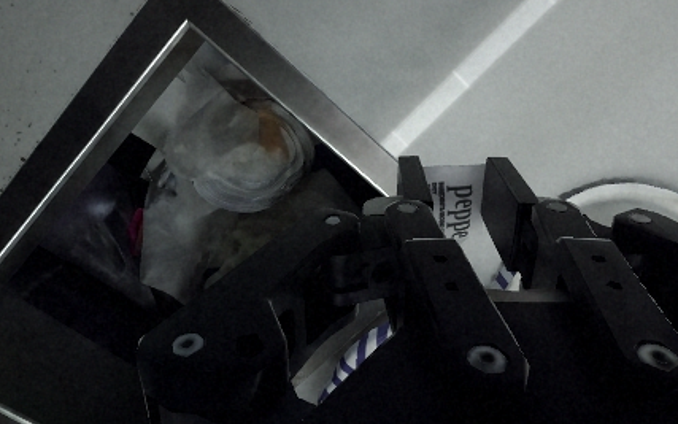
In this picture, how far from the camera is the point at [650, 402]?
7.2 cm.
Answer this for the image: the point at [640, 77] closer to the camera than the point at [292, 135]?
Yes.
Is the point at [37, 402] farther from the camera than the dome lid near [289, 154], or is it the other way around?
The dome lid near [289, 154].
Any idea how far the point at [37, 402] is from the dome lid near [289, 154]?
24.1 cm.
